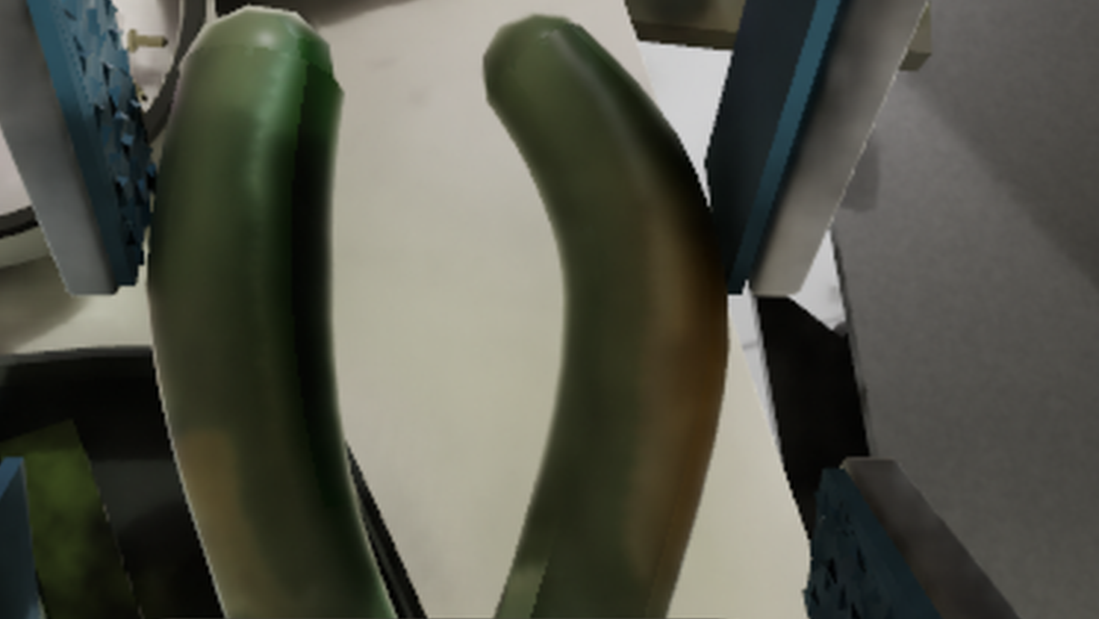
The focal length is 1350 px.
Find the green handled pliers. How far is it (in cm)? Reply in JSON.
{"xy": [231, 449], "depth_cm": 14.6}
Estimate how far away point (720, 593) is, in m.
0.214
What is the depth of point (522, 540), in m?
0.150
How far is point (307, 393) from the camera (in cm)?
14.9
